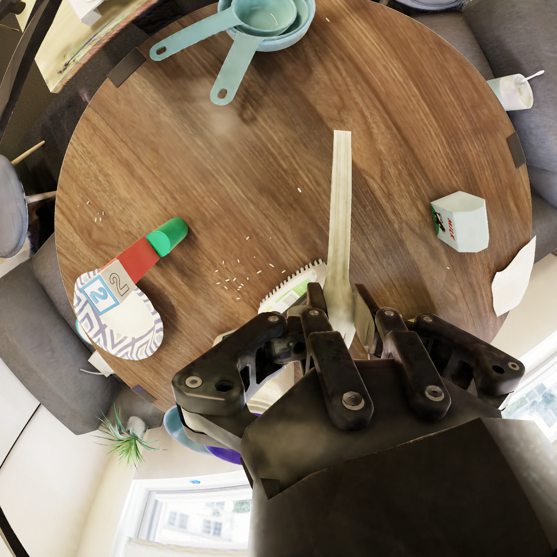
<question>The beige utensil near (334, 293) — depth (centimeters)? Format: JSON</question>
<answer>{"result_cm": 15.8}</answer>
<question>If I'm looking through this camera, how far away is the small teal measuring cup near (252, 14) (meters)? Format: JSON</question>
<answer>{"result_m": 0.193}</answer>
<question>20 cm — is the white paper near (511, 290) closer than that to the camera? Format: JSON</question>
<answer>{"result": false}</answer>
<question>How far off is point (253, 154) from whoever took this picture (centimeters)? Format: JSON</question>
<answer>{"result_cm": 28.3}</answer>
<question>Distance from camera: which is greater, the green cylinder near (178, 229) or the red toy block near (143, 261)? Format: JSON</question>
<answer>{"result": "green cylinder"}</answer>
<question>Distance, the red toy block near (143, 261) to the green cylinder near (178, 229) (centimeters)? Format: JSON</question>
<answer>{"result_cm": 6.5}</answer>
